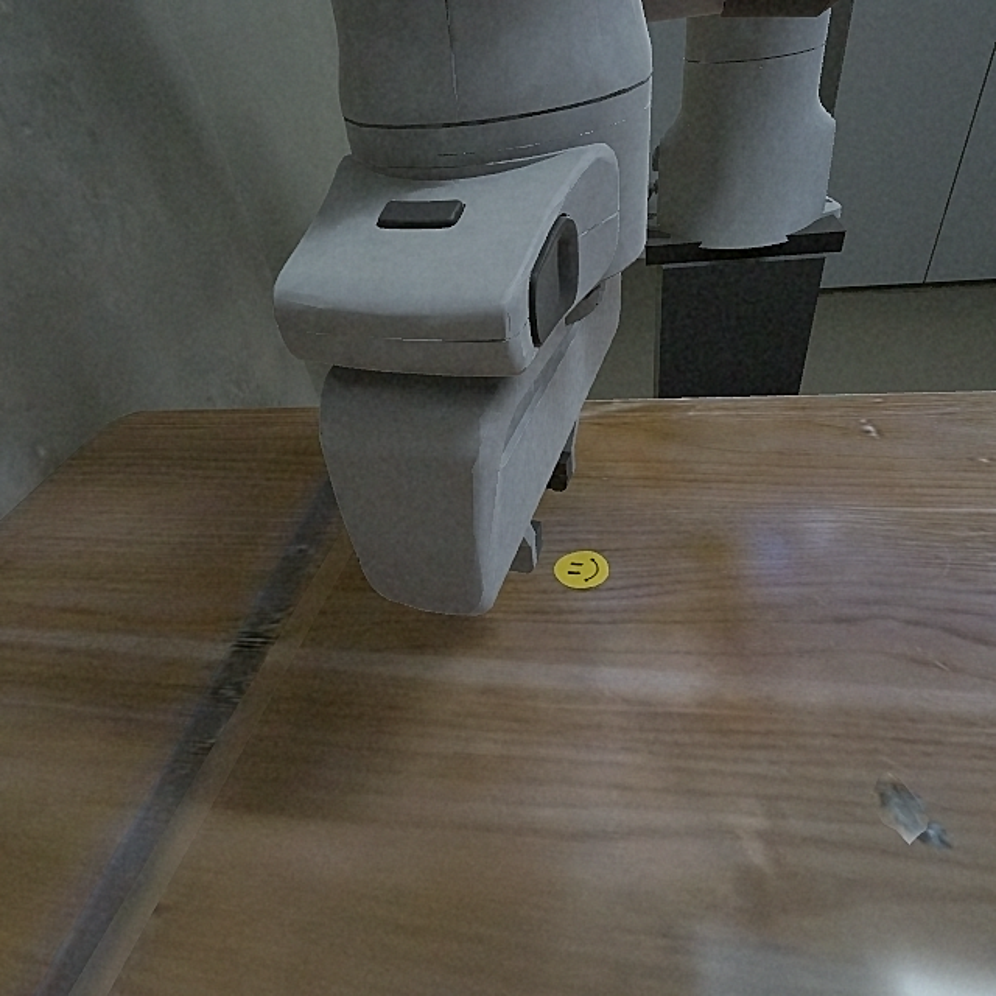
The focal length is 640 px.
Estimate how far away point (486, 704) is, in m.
0.268
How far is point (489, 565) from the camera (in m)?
0.174
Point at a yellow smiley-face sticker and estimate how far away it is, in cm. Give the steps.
Location: (576, 576)
Edge pixels: (554, 569), (608, 569)
Size in pixels = 608 - 554 = 54 px
True size: about 2.7 cm
Distance = focal length * true size / size in pixels = 640 * 2.7 / 54 = 32.0 cm
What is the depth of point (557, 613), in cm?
30.0
